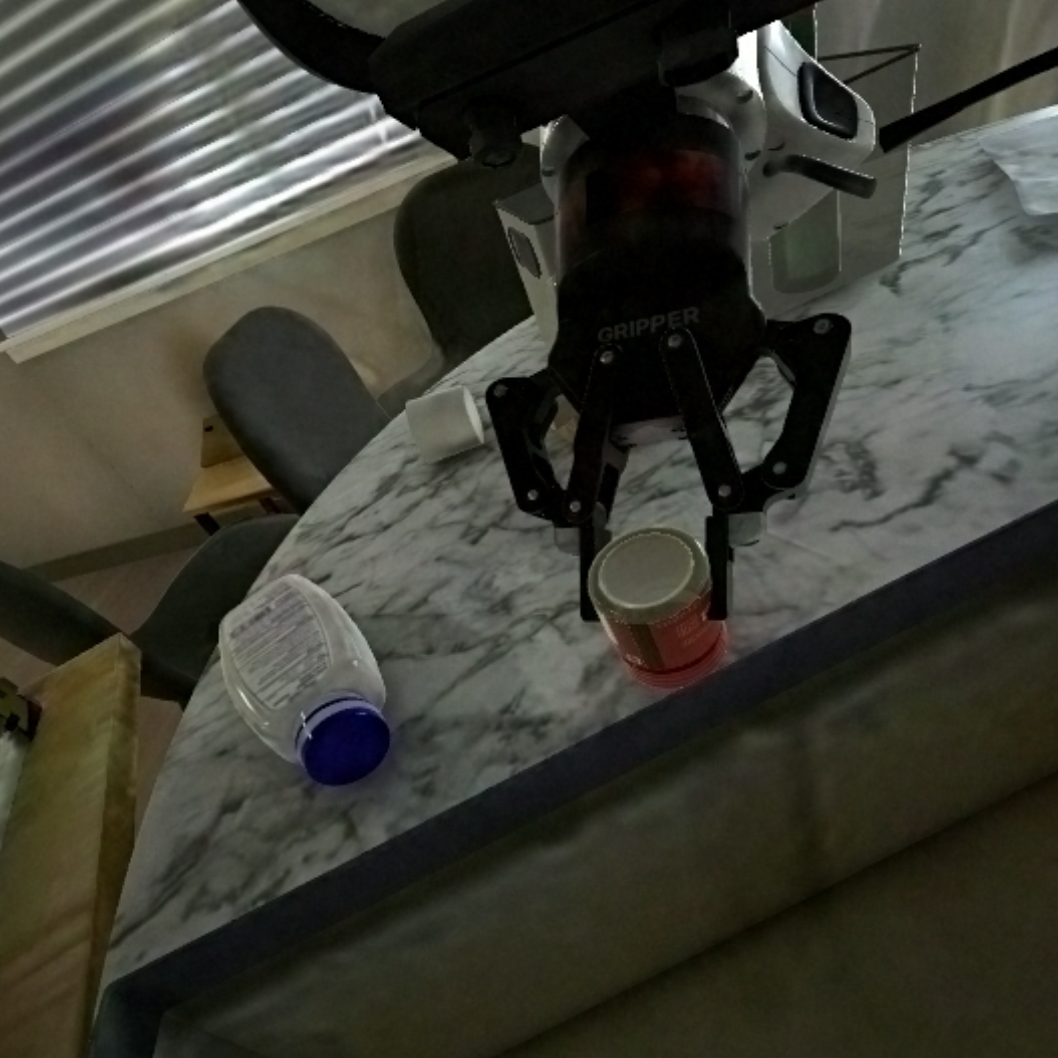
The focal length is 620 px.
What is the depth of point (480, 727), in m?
0.282
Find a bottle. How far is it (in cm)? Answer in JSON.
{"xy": [316, 647], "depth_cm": 29.9}
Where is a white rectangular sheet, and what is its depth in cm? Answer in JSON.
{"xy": [1042, 159], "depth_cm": 47.9}
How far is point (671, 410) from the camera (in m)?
0.229
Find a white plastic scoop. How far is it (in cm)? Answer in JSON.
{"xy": [454, 416], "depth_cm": 45.3}
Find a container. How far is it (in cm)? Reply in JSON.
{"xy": [639, 569], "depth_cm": 22.8}
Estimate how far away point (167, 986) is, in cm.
12.1
